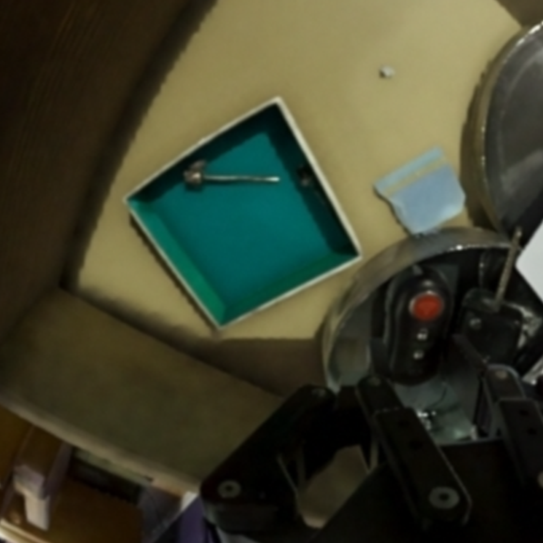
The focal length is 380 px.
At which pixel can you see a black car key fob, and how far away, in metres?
[417, 289], 0.150 metres

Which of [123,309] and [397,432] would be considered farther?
[123,309]

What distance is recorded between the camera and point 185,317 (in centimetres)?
18.7

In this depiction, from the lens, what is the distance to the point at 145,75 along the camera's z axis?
5.35 inches

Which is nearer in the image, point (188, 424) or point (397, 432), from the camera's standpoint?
point (397, 432)

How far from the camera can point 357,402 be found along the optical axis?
115mm

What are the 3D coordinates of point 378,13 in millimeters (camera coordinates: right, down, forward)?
(36, -101, 120)

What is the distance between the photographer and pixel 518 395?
95 mm

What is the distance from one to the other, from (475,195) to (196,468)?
169 mm

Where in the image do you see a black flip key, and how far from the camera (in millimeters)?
(491, 336), 151 millimeters

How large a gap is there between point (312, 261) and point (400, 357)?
6.1 cm

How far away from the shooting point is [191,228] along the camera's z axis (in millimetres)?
163

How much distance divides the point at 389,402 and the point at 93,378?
12.0 centimetres

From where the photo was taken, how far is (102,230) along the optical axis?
0.548 ft

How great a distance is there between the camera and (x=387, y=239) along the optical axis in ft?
0.54

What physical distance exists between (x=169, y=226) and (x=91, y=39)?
9.0 centimetres

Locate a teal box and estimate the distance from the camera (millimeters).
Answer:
(292, 234), 162 millimeters

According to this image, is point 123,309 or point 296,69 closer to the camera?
point 296,69

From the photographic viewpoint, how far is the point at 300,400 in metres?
0.11

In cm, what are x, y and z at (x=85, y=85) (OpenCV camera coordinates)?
(-5.9, -5.7, 9.9)
